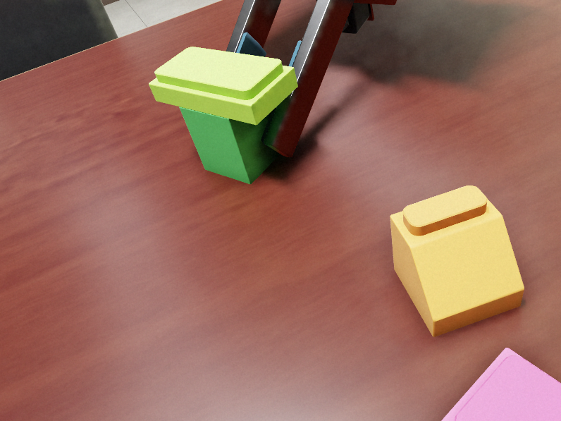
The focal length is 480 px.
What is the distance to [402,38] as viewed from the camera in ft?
1.01

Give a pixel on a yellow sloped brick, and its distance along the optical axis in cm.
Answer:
[461, 232], 14.9 cm

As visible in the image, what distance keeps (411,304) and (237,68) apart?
122mm

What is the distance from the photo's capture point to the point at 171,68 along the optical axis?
0.22 metres

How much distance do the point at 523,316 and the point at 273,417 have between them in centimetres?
8.7

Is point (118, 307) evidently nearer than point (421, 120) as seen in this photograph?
Yes

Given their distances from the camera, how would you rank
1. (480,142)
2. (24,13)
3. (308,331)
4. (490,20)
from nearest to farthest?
(308,331) → (480,142) → (490,20) → (24,13)

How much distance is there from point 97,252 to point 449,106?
0.19 m

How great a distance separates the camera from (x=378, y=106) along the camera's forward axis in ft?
0.85

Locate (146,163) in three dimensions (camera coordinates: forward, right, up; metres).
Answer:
(0.267, -0.074, 0.026)

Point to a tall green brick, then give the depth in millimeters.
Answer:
(247,156), 226 millimeters

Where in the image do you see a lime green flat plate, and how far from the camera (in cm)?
(217, 87), 20.3 cm

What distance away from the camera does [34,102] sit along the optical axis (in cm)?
35.6

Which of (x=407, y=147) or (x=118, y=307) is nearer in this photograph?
(x=118, y=307)

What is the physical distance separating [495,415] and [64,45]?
0.49 metres

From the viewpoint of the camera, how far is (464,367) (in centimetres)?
14.7

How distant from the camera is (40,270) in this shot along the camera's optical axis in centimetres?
22.2

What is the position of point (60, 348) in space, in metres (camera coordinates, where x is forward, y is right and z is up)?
(0.187, -0.084, -0.053)

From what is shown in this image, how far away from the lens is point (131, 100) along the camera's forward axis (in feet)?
1.07

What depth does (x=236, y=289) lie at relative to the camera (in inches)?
7.45
